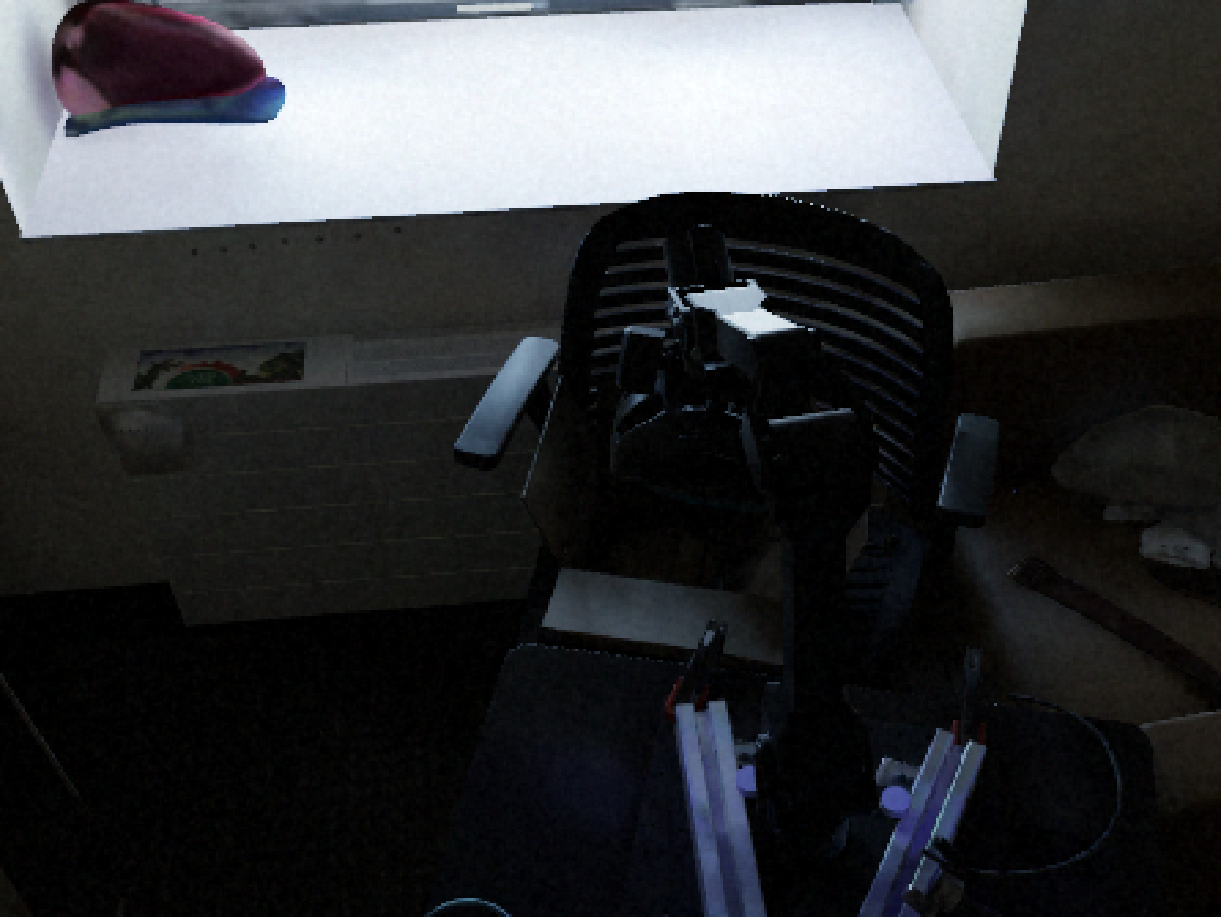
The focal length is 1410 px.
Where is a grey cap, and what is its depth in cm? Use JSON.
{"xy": [1164, 439], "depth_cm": 177.3}
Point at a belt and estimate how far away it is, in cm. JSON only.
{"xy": [1181, 661], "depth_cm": 165.2}
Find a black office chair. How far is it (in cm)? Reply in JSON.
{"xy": [513, 395], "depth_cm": 160.8}
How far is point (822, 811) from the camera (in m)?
1.084
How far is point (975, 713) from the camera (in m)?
1.247
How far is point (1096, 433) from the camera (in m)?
1.816
